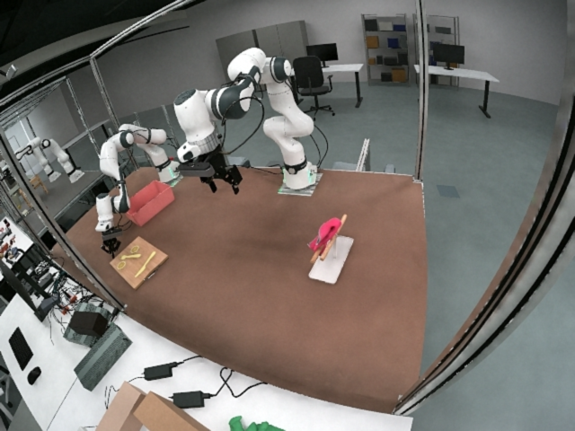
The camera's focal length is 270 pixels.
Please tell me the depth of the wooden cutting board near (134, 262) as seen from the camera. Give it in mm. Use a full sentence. The wooden cutting board near (134, 262) is at a depth of 1213 mm.
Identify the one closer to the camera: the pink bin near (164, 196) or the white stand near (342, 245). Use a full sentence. Comparing the pink bin near (164, 196) and the white stand near (342, 245), the smaller distance from the camera belongs to the white stand.
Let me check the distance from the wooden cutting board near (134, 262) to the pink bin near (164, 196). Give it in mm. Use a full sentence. The distance from the wooden cutting board near (134, 262) to the pink bin near (164, 196) is 509 mm.
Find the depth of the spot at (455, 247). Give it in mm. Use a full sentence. The spot at (455, 247) lies at roughly 1817 mm from the camera.
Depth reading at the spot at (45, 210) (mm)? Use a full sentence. The camera's distance to the spot at (45, 210) comes out to 660 mm.
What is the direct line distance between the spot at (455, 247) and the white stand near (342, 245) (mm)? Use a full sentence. Measured in 3D, the distance from the spot at (455, 247) to the white stand near (342, 245) is 1329 mm.
